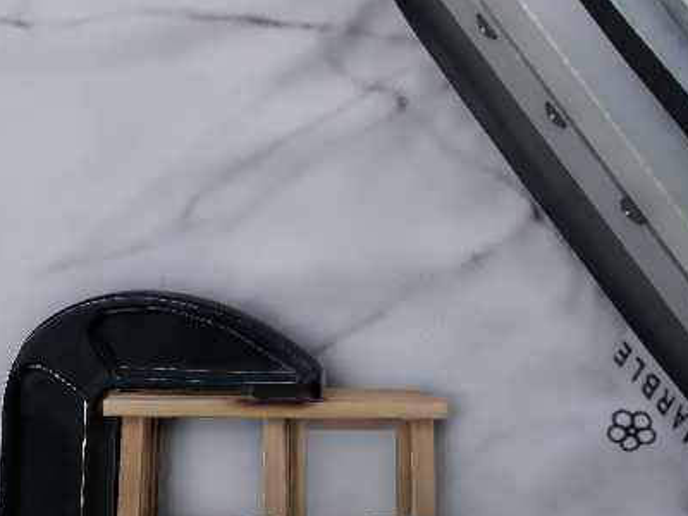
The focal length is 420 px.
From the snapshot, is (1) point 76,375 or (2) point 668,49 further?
(1) point 76,375

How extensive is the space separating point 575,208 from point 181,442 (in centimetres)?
20.6

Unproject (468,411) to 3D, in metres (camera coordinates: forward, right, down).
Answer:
(0.194, 0.057, 0.069)

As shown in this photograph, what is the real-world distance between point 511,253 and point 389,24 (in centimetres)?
11.8

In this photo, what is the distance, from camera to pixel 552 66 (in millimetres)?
126

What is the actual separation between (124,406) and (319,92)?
161 millimetres

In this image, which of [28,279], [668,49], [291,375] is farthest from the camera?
[28,279]

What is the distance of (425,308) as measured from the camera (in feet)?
0.628

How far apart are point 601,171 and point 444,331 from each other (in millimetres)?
92

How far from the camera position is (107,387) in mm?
184

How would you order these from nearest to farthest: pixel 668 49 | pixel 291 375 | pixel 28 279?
1. pixel 668 49
2. pixel 291 375
3. pixel 28 279

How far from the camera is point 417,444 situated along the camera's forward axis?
183 millimetres

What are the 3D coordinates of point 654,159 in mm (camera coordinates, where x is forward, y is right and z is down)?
(120, 92, -29)

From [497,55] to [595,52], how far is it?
0.115 feet

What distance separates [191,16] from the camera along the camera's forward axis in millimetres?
191

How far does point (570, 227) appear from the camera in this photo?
0.192 m

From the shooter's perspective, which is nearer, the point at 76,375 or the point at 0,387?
the point at 76,375

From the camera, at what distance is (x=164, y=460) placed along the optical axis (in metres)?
0.203

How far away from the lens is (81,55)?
194 millimetres

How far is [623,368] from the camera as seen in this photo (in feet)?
0.616

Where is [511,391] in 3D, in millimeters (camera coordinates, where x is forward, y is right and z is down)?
(193, 77, 60)

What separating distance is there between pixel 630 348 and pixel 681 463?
2.05 inches
